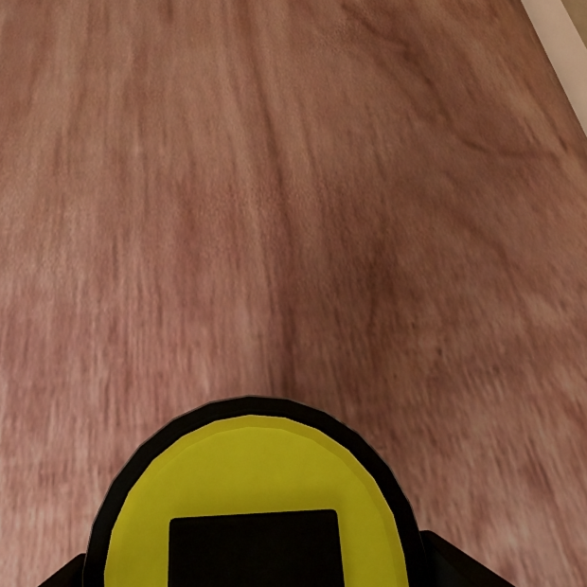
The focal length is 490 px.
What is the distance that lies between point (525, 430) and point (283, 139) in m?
0.142

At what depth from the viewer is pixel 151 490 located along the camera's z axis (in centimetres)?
9.1

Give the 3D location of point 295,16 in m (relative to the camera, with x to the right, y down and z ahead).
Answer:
(0.001, -0.132, 0.239)

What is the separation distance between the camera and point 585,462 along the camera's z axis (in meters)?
0.158

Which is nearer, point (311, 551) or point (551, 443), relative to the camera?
point (311, 551)

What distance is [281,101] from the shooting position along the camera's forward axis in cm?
21.5

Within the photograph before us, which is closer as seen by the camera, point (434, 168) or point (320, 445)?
point (320, 445)

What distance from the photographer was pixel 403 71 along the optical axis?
9.00 inches

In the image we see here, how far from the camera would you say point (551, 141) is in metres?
0.217

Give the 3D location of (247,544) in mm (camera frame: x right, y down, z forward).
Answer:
(-9, 46, 87)

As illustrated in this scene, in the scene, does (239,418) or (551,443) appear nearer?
(239,418)

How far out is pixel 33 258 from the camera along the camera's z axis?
0.173 meters

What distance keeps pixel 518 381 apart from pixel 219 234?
118 mm

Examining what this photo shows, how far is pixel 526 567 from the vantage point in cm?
14.3

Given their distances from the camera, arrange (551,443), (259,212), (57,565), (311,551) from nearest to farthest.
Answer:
(311,551)
(57,565)
(551,443)
(259,212)

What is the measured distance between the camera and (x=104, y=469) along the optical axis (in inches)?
5.69

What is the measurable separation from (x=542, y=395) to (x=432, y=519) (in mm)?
57

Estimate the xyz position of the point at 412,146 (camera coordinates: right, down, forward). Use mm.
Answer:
(49, -61, 210)

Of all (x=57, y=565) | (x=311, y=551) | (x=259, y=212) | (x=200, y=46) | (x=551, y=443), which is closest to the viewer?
(x=311, y=551)

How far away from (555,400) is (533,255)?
56 mm

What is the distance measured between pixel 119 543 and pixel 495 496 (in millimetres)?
115

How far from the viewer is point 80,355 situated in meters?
0.159

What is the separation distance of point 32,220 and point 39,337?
49mm
